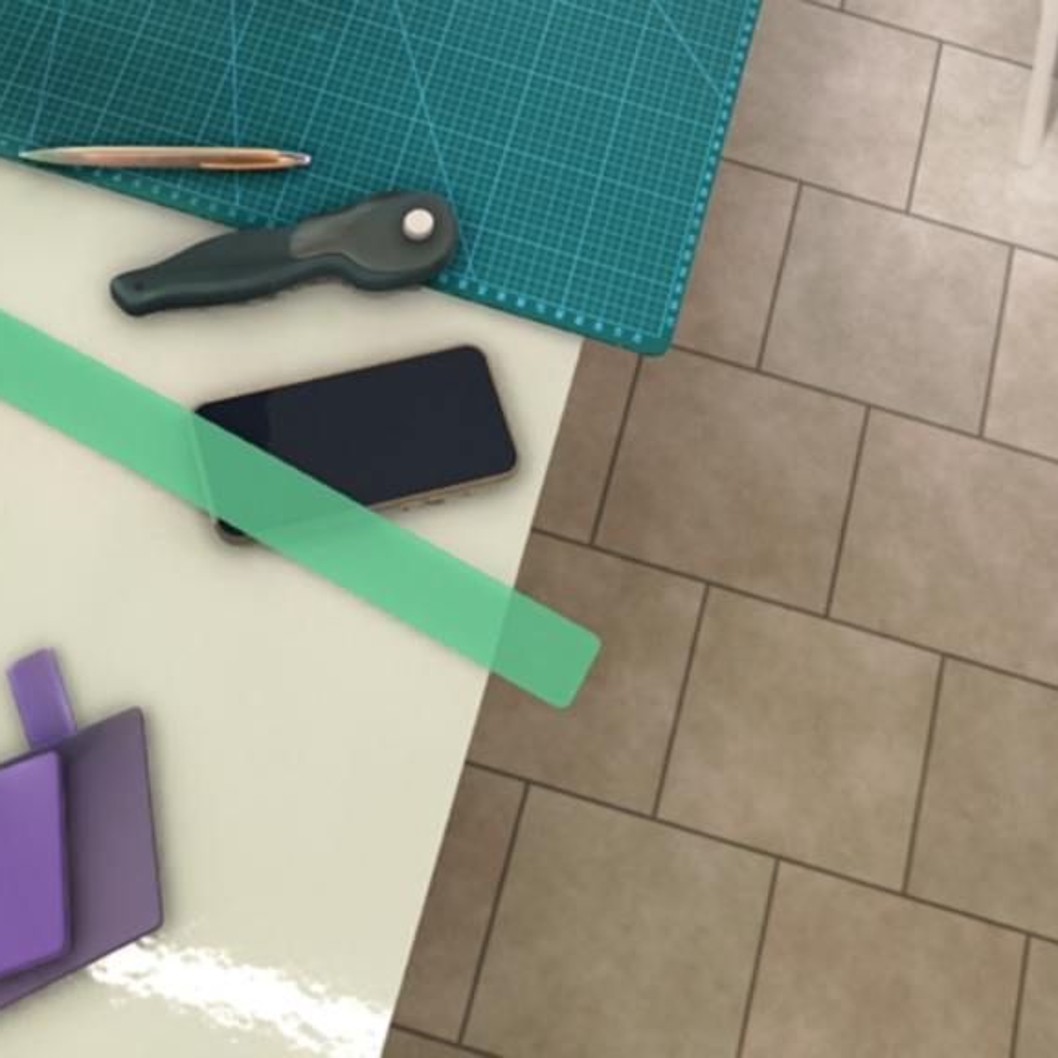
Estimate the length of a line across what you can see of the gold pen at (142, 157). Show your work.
Physical size: about 13.8 cm
Endpoints: (31, 157), (310, 157)
Apparent size = 310 - 31 = 279 px
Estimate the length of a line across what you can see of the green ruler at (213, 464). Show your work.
Physical size: about 3.8 cm
Endpoints: (192, 503), (230, 433)
Apparent size = sqrt((230 - 192)^2 + (503 - 433)^2) = 80 px
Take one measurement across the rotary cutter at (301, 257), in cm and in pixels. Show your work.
Physical size: about 17.1 cm
Endpoints: (112, 296), (459, 226)
Apparent size = sqrt((459 - 112)^2 + (296 - 226)^2) = 354 px
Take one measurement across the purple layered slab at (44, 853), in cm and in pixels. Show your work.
Physical size: about 13.7 cm
Endpoints: (35, 991), (58, 666)
Apparent size = sqrt((58 - 35)^2 + (991 - 666)^2) = 326 px
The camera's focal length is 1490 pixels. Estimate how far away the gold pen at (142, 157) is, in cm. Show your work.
Depth = focal length * physical size / apparent size = 1490 * 13.8 / 279 = 73.7 cm
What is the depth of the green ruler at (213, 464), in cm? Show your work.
Depth = focal length * physical size / apparent size = 1490 * 3.8 / 80 = 70.8 cm
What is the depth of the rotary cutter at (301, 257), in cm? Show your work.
Depth = focal length * physical size / apparent size = 1490 * 17.1 / 354 = 72.0 cm
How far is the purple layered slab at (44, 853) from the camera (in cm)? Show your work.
Depth = focal length * physical size / apparent size = 1490 * 13.7 / 326 = 62.6 cm
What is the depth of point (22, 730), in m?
0.655
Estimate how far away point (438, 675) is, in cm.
68.1
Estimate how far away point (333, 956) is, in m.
0.635
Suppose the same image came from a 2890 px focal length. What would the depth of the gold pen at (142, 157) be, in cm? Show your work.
Depth = focal length * physical size / apparent size = 2890 * 13.8 / 279 = 142.9 cm
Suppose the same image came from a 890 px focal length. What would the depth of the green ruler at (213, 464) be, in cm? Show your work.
Depth = focal length * physical size / apparent size = 890 * 3.8 / 80 = 42.3 cm
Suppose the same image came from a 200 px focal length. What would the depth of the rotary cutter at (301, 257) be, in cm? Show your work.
Depth = focal length * physical size / apparent size = 200 * 17.1 / 354 = 9.7 cm
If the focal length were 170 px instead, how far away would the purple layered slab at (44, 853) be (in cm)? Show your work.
Depth = focal length * physical size / apparent size = 170 * 13.7 / 326 = 7.1 cm
